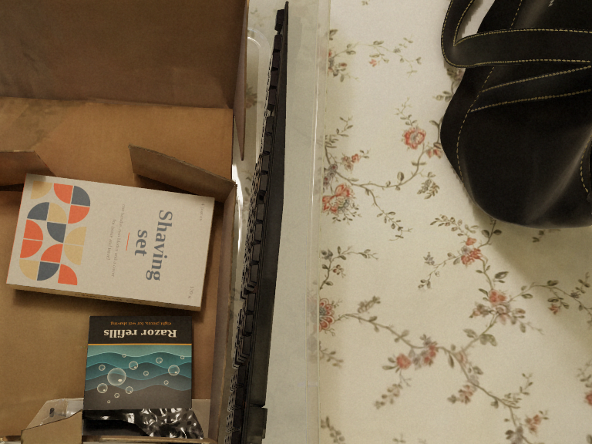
What's the camera depth reading for the white shaving set box @ (132, 265) in centimetres? Leave out the unit.
89.3
What depth does the camera see the point at (528, 160) at in centimetres? Leave out the unit.
83.8
The point at (405, 409) is how far from the camera in centimetres? Leave out the unit.
90.4
What's the distance from my viewpoint to the point at (398, 37) in centimetres? Leave out the unit.
101.2
